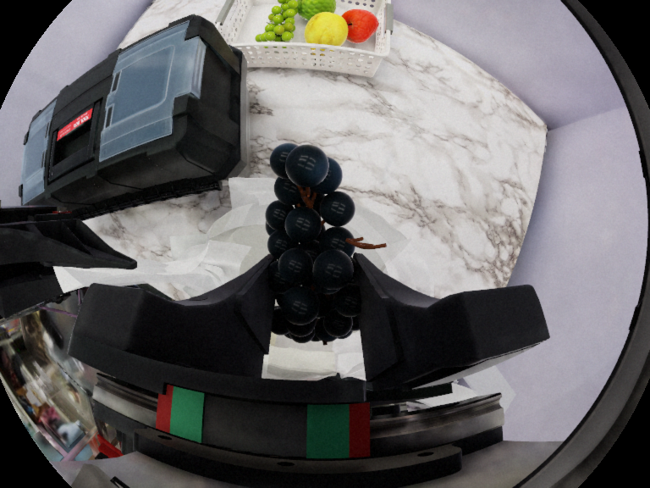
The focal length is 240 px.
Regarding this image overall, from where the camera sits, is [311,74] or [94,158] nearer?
[94,158]

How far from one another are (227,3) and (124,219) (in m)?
0.457

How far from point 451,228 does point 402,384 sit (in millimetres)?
384

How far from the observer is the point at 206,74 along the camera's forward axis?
0.598 feet

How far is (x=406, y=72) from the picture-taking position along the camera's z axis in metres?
0.356

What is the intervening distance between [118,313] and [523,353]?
0.545m

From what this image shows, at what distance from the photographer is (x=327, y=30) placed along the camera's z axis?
0.282 metres

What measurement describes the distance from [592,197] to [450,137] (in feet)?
1.063

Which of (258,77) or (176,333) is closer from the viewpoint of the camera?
(176,333)

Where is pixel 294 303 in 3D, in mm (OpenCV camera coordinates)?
(-13, 27, 106)

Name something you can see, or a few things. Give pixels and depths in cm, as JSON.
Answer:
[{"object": "black toolbox", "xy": [107, 127], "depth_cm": 15.9}, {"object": "red fake fruit", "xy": [361, 23], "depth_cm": 28.1}, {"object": "dark fake grapes", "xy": [295, 278], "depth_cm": 11.1}]

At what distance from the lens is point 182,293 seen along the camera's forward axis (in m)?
0.389

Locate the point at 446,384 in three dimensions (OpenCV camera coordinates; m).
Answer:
(0.042, 0.049, 0.067)

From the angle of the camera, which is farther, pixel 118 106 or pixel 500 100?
pixel 500 100

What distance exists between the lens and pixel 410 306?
0.061 metres

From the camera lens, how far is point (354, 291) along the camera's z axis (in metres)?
0.123

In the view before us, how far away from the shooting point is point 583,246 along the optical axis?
0.850 feet

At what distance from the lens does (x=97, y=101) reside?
158 mm
